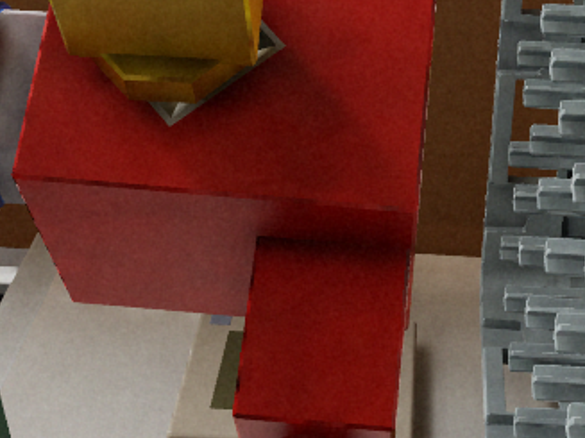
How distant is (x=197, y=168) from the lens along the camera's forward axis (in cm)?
11.2

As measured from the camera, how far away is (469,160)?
0.94 metres

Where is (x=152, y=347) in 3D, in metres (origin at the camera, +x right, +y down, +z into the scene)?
(-0.079, 0.073, 0.876)

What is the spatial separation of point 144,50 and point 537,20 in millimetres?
673

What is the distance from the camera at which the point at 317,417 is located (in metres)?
0.11

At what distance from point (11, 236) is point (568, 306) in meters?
0.50

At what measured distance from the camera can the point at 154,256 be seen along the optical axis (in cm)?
12.4

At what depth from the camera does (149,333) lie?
0.89 m

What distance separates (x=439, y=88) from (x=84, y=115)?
0.82 m

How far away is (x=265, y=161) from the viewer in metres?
0.11

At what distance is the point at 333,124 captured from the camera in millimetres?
113

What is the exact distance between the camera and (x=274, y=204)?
11.2 cm

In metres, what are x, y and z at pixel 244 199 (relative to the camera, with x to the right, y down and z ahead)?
(-0.004, -0.001, 0.111)

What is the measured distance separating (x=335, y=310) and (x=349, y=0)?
0.079 ft

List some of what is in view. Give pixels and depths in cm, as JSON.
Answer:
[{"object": "red mechanism", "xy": [328, 285], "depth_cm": 11.5}]
